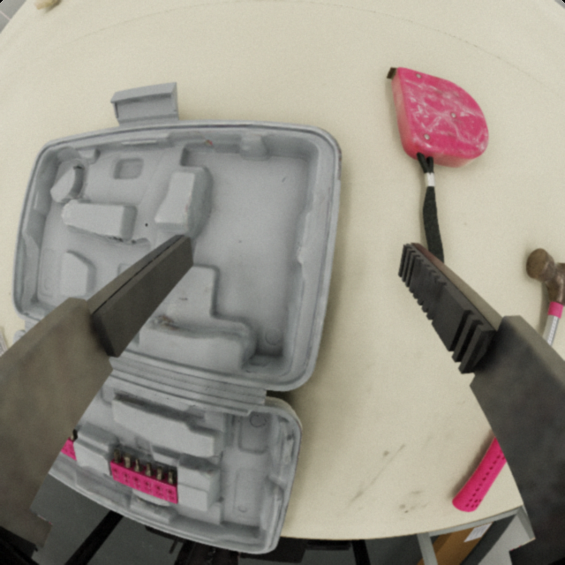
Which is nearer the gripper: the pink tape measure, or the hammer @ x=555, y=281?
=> the pink tape measure
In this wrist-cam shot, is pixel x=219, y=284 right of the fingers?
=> no
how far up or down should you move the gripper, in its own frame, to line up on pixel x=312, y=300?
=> 2.4 cm down
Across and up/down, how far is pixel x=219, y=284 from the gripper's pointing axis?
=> 3.7 cm left and 2.6 cm down
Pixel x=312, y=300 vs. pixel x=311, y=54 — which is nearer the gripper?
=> pixel x=312, y=300
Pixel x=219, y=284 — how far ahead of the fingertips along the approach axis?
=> 2.3 cm
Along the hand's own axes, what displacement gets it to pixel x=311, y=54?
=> 0.7 cm right, 10.6 cm up and 9.3 cm forward
